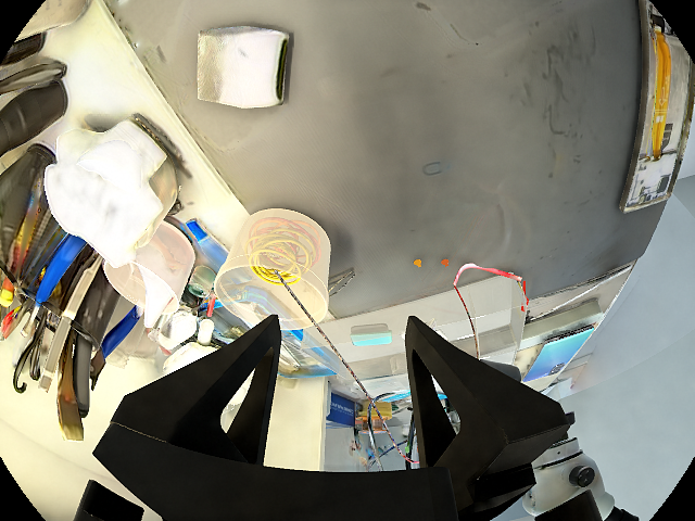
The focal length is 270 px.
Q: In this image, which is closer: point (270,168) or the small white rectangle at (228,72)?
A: That's the small white rectangle at (228,72).
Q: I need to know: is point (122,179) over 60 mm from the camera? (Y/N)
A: Y
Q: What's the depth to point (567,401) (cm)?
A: 43.5 cm from the camera.
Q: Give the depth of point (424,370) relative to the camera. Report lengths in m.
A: Estimated at 0.100 m.
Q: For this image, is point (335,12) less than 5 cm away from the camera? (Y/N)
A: N
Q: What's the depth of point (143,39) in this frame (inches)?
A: Maybe 3.0 in.
